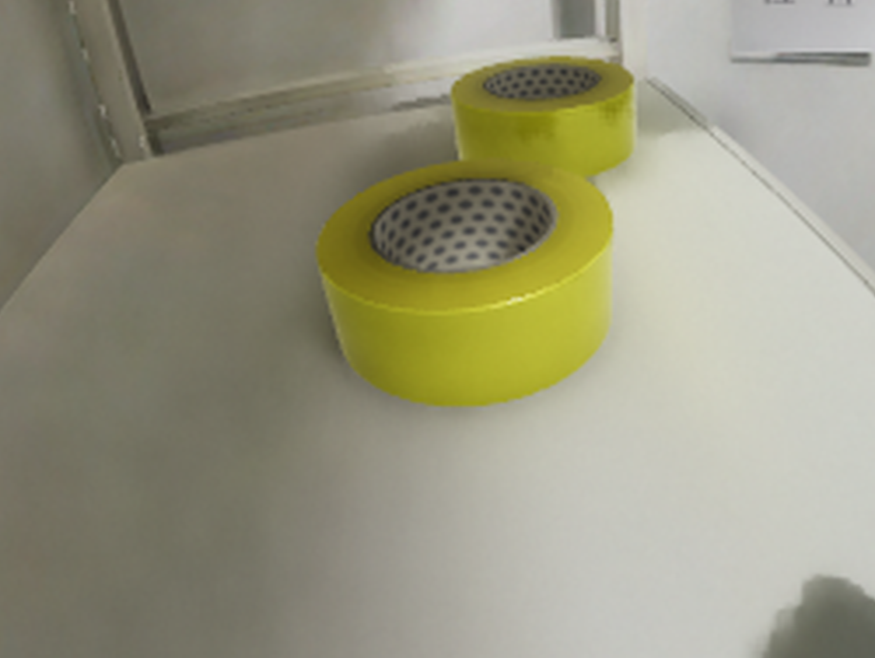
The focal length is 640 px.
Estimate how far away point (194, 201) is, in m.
0.459
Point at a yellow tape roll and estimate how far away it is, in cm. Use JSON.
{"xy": [537, 208], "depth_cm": 28.8}
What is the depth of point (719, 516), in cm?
17.9
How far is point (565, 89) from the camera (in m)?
0.459
